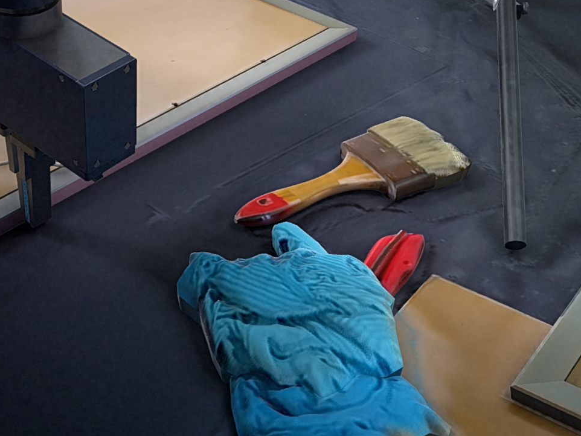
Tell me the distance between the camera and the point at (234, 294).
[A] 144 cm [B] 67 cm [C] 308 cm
[B] 67 cm
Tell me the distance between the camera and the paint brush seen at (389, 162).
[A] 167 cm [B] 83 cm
[B] 83 cm
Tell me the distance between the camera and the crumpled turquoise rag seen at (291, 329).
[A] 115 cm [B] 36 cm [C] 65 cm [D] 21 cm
[C] 65 cm
